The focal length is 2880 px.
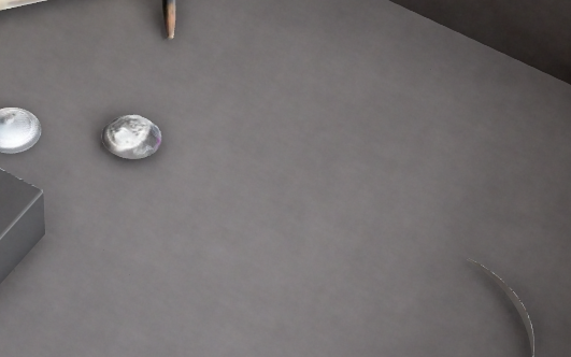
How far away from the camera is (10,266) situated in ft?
4.51

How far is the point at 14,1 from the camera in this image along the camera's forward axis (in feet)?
4.88

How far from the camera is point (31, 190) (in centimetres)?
137.2

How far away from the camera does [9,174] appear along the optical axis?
4.521 ft

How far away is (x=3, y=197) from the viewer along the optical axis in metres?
1.37

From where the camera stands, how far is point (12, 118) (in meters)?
1.43

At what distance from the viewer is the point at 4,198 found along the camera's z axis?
4.489ft

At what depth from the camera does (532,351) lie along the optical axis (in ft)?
4.45

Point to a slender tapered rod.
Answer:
(170, 2)
